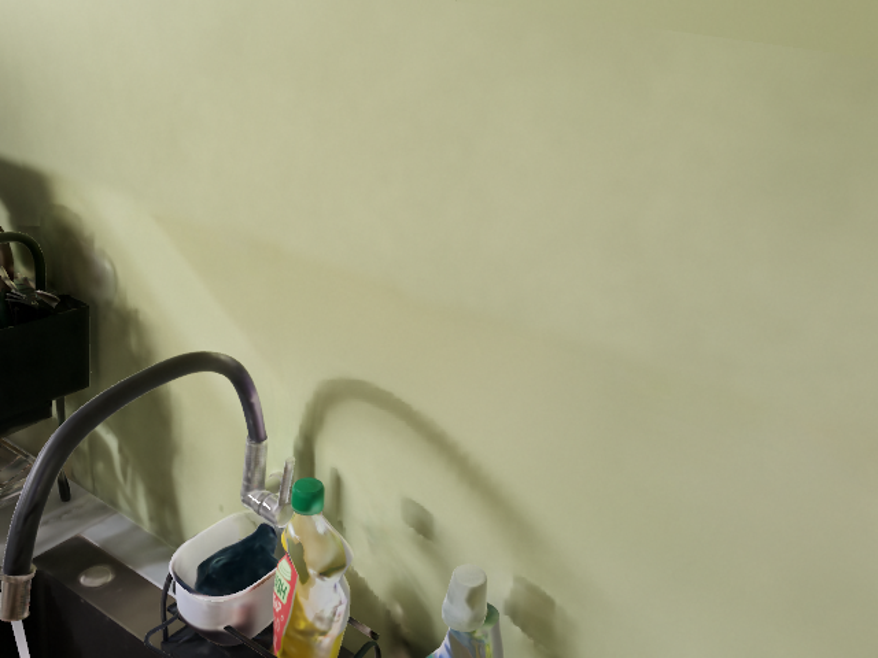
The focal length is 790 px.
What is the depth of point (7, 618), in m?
0.616
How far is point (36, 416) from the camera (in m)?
1.019
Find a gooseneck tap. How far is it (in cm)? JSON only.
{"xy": [251, 484], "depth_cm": 87.6}
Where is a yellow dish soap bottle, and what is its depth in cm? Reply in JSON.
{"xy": [301, 592], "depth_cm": 79.8}
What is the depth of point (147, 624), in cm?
97.0
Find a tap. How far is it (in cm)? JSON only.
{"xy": [273, 513], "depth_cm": 86.4}
